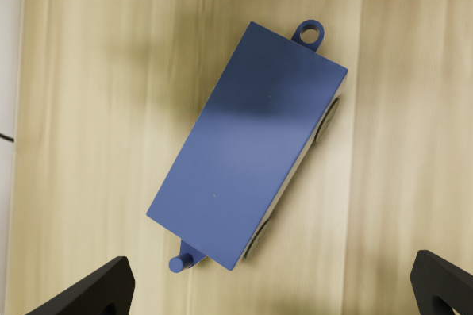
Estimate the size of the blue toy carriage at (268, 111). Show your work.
True span ≈ 19.5 cm
Endpoints: (182, 270), (317, 21)
Span in the image = sqrt((317 - 182)^2 + (270 - 21)^2) = 283 px
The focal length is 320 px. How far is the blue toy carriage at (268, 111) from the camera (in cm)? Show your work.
Distance = focal length * true span / span in the image = 320 * 19.5 / 283 = 22.0 cm
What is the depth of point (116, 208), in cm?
27.3
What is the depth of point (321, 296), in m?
0.240
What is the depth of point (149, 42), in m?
0.269
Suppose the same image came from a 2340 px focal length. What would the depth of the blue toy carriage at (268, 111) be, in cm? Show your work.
Distance = focal length * true span / span in the image = 2340 * 19.5 / 283 = 161.2 cm
